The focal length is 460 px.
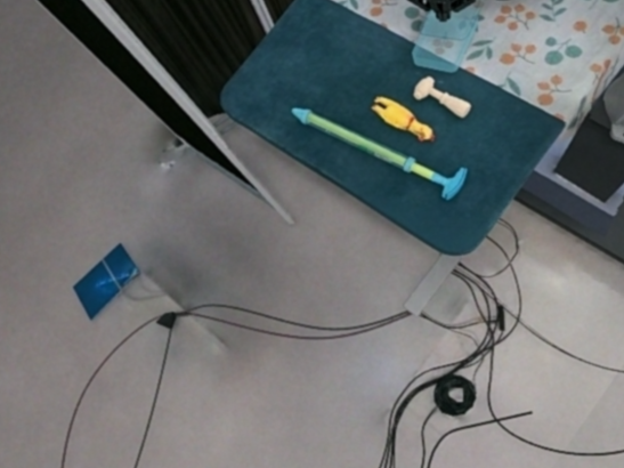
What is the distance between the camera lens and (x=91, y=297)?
184.9cm

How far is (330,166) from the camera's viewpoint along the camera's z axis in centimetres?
101.1

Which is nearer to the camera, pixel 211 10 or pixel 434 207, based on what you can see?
pixel 434 207

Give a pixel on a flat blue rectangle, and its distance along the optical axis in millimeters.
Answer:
(107, 287), 1845 millimeters

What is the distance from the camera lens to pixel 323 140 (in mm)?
1033

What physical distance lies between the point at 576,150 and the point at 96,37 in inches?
43.46

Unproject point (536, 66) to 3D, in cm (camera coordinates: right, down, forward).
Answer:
(47.2, -35.1, 95.8)

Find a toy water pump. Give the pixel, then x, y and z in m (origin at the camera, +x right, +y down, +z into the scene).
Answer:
(317, 120), at (0.014, -0.251, 1.018)

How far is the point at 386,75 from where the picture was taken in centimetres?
104.2

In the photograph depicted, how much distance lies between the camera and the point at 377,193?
3.168ft

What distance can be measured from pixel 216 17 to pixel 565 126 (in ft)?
3.509

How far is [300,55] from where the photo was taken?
111.6cm

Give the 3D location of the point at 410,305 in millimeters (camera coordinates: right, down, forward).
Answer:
(325, 233, 1516)

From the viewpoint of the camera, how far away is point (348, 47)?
1.089 metres

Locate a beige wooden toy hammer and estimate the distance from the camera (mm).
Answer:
(456, 103), 947 mm

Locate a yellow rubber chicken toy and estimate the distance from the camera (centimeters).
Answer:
(402, 119), 96.0 centimeters

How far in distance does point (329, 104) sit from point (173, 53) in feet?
2.283

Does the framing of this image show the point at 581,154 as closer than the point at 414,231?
No

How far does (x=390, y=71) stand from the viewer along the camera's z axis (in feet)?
3.420

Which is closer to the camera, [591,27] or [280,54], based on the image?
[591,27]

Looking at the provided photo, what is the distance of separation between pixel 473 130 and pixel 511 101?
0.327ft
